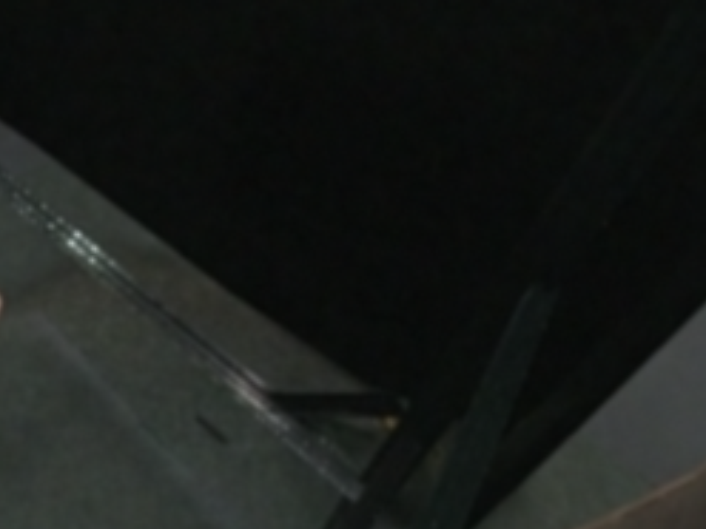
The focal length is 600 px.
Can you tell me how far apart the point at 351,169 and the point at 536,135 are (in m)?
0.43

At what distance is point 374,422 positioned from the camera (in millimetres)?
1861

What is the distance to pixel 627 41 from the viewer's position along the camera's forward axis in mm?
1291

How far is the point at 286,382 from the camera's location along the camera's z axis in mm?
1824

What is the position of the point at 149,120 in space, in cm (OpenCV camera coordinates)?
(-65.4, -46.2, 177.9)

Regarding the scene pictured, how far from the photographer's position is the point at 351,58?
1424mm

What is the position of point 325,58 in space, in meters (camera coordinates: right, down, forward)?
(-0.074, -0.512, 1.439)

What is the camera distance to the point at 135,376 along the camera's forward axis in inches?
63.37

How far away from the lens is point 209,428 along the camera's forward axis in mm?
1606

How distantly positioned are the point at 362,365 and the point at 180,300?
1.892 feet

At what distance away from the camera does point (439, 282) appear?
1680mm

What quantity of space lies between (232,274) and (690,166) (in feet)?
3.88

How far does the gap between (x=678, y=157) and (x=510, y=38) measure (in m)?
0.39

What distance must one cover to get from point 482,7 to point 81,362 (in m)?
1.32

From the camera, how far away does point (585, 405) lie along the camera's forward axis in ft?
4.23

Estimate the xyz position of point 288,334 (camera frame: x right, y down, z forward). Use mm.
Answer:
(-229, 203, 1965)

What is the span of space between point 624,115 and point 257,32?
86.4cm

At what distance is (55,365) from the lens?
1521mm
